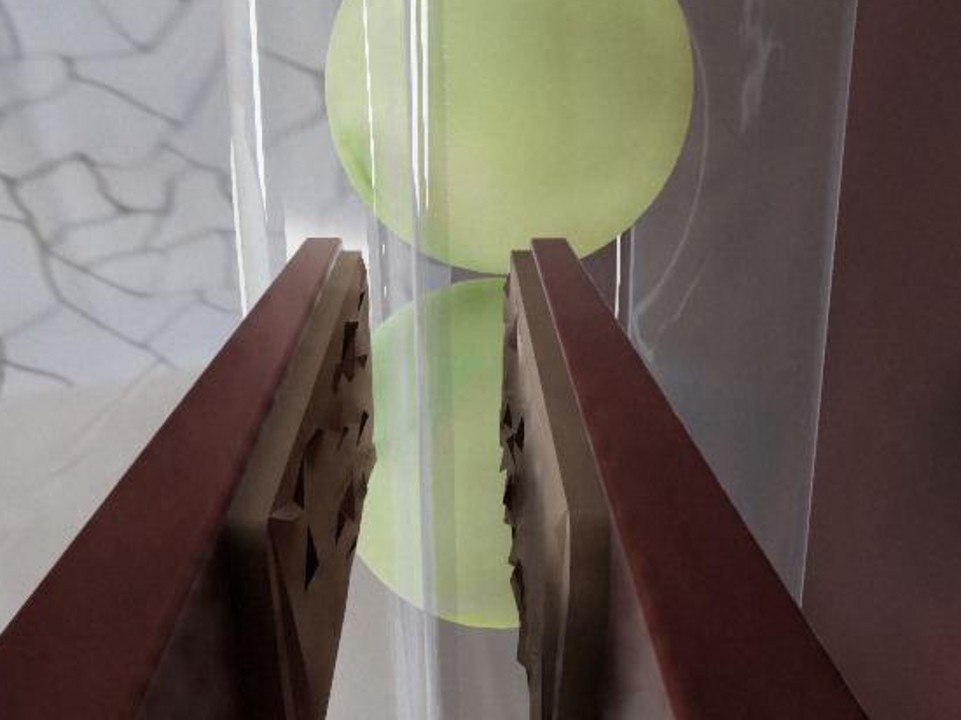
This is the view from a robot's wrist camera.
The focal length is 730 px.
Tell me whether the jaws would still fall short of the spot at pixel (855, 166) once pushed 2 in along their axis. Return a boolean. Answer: False
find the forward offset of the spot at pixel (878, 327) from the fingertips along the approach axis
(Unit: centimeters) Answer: 2.5 cm
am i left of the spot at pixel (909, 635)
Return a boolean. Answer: True
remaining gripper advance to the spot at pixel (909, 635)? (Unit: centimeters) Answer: 0.6 cm
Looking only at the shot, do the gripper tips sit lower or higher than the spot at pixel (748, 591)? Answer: Higher
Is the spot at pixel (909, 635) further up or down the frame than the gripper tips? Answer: Down
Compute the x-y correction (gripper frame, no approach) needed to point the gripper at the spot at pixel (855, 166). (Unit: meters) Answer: 0.060 m right; 0.010 m up
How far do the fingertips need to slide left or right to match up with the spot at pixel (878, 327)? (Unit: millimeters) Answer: 61 mm right
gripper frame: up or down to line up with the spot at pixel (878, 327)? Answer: Down
